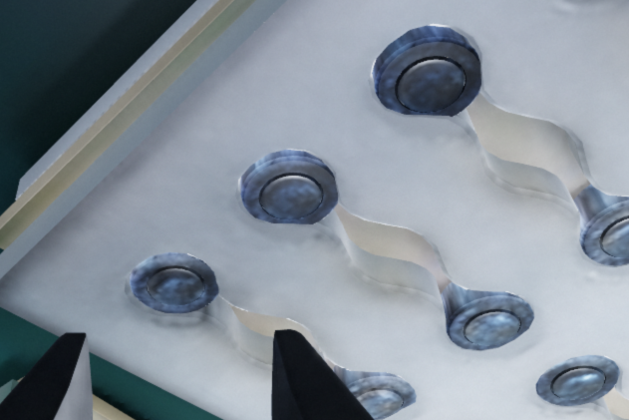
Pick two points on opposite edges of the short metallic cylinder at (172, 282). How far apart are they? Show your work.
Real span ≈ 1.2 cm
Edges: (129, 282), (216, 282)
Span in pixels = 216 - 129 = 87 px
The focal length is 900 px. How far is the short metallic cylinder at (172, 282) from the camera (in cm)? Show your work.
Depth = focal length × real span / span in pixels = 900 × 1.2 / 87 = 12.4 cm
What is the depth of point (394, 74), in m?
0.100
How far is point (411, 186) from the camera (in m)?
0.110
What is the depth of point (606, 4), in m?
0.095
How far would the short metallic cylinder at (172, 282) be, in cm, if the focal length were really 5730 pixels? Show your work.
Depth = focal length × real span / span in pixels = 5730 × 1.2 / 87 = 79.0 cm
